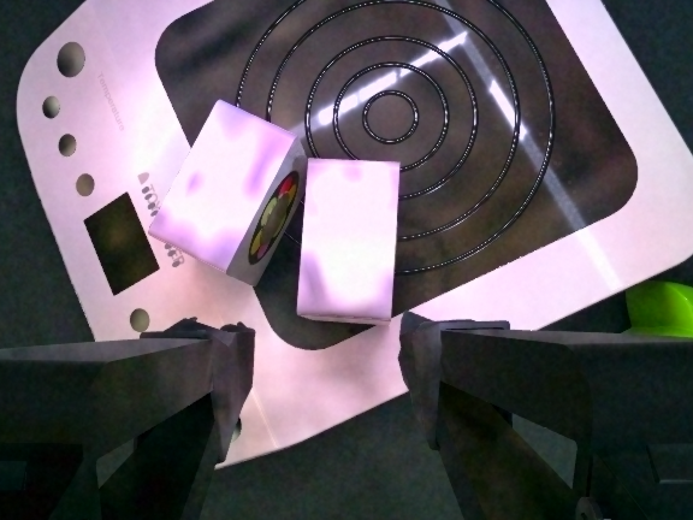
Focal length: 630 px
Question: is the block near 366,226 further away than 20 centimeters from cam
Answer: No

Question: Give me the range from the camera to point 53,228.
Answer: 20.4 centimeters

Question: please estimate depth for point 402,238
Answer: 18.4 centimeters

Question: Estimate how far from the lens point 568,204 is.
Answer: 18.2 centimeters

